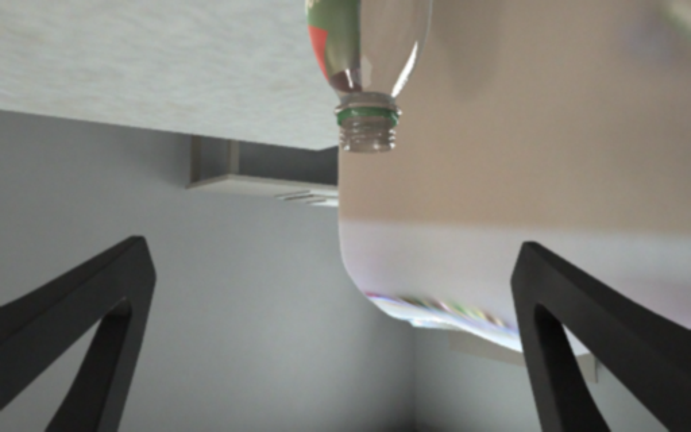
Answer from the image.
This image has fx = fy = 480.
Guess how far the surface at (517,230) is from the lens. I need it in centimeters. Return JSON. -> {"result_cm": 23.4}
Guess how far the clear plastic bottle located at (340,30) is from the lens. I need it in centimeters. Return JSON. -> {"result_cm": 21.4}
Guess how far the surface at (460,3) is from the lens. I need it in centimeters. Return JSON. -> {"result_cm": 26.6}
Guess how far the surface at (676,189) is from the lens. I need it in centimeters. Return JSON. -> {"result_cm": 20.1}
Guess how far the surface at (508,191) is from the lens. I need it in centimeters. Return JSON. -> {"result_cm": 23.8}
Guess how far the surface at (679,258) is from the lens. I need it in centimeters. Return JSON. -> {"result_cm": 20.0}
